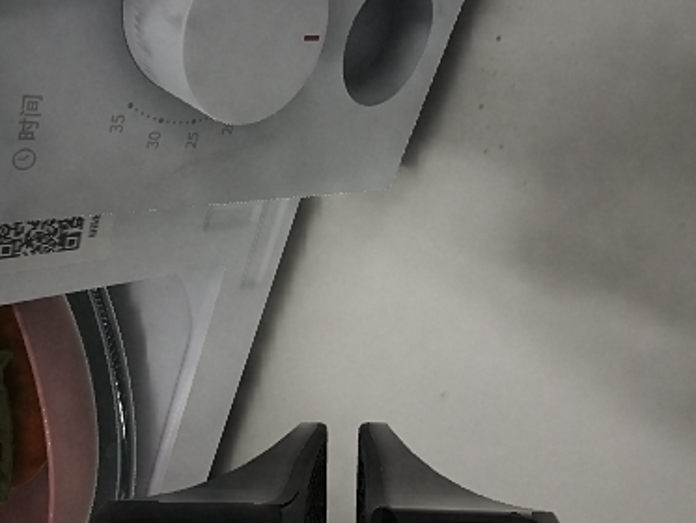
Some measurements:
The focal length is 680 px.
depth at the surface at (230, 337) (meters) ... 0.269
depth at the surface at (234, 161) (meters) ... 0.169
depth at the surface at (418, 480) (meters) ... 0.099
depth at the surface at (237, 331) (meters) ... 0.271
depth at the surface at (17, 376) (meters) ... 0.295
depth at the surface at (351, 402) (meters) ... 0.277
